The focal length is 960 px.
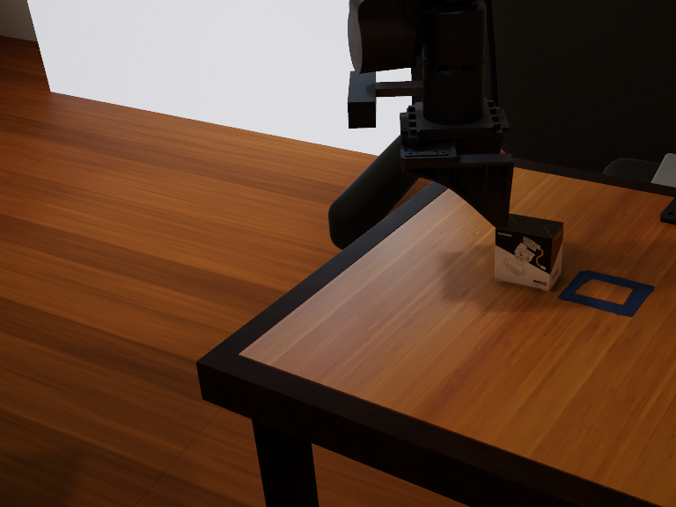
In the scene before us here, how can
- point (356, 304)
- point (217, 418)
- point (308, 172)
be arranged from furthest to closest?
point (308, 172)
point (217, 418)
point (356, 304)

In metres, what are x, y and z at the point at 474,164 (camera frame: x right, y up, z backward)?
(0.123, 0.080, -0.866)

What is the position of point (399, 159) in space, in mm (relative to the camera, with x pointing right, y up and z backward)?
(135, 207, -2124)

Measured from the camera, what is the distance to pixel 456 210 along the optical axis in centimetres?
114.1

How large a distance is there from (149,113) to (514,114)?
1.083 m

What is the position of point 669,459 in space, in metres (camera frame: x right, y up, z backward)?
(0.255, -0.159, -0.740)

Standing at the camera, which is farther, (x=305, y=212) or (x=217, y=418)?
(x=305, y=212)

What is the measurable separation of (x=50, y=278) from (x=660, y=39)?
135.7 cm

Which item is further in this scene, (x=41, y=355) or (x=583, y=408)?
(x=41, y=355)

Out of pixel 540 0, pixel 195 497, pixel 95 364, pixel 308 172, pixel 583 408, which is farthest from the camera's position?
pixel 308 172

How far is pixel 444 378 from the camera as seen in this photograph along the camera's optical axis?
85.1 cm

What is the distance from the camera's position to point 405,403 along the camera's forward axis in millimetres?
824

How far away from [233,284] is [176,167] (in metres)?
0.555

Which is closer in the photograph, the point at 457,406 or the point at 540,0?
the point at 457,406

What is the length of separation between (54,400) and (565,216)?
1.051m

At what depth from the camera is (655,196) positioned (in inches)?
44.78

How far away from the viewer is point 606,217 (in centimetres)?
109.9

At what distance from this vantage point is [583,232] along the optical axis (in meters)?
1.071

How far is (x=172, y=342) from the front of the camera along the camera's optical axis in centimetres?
185.8

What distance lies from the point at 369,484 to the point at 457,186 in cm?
76.6

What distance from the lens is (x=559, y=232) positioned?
95.8 cm

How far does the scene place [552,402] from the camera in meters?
0.812

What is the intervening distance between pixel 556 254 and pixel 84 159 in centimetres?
179.5
